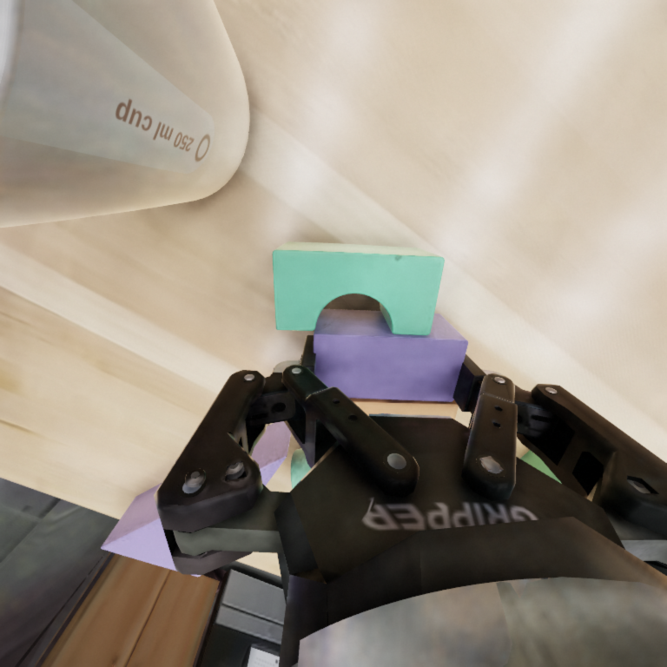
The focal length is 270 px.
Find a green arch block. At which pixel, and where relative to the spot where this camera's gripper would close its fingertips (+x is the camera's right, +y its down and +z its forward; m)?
(399, 293), offset (0.003, -0.026, -0.046)

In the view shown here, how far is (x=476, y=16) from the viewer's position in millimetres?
115

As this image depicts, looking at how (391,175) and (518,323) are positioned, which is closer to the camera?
(391,175)

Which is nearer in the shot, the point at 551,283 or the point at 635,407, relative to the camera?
the point at 551,283

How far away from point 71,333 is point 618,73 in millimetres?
319

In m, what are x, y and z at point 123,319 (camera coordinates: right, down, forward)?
(-0.129, -0.009, 0.168)

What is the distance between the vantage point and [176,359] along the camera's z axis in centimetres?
18.0

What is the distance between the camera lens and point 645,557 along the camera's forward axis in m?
0.071

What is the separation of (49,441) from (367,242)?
0.907 ft

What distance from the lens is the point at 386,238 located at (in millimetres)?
150

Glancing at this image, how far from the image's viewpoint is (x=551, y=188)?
0.141 meters

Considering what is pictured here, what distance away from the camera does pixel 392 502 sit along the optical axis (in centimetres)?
6.6

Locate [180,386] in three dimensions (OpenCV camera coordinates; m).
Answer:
(-0.106, 0.037, 0.189)

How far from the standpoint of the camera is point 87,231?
148 millimetres

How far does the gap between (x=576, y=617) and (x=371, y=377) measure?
112mm

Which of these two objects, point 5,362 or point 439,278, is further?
point 5,362

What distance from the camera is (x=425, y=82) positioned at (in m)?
0.123

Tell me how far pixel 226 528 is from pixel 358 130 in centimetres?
16.2
